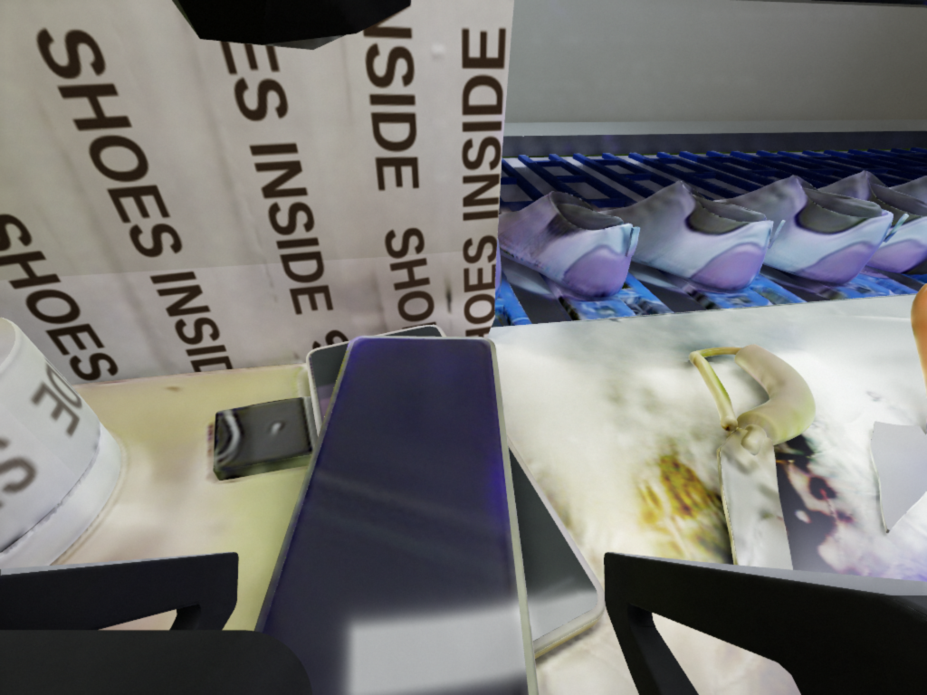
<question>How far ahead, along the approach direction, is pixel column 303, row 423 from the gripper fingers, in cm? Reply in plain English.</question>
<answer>About 8.0 centimeters, forward only.</answer>
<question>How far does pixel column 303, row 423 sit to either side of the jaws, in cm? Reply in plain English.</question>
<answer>Estimate: 6.6 centimeters left.</answer>
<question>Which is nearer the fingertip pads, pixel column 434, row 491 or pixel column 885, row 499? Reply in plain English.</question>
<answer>Pixel column 434, row 491 is nearest.</answer>
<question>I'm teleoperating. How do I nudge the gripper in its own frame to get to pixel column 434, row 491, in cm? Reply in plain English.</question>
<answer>Move 0.1 centimeters right, 1.1 centimeters up and 3.8 centimeters forward.</answer>
